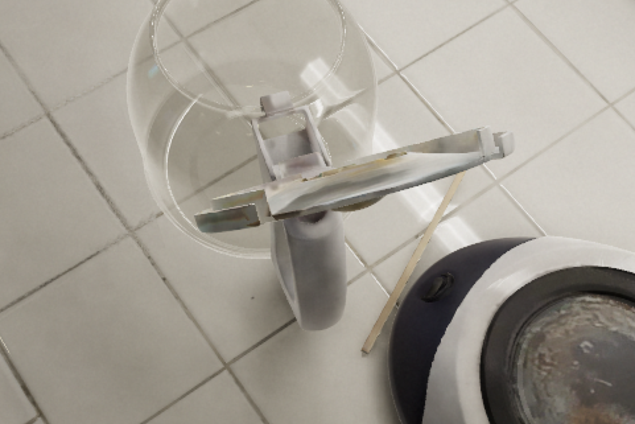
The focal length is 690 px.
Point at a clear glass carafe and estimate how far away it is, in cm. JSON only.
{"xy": [260, 175], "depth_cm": 34.9}
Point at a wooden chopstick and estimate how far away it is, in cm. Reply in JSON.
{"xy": [413, 260], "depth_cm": 44.7}
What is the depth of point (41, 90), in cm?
48.2
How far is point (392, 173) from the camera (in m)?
0.197
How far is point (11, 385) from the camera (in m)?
0.412
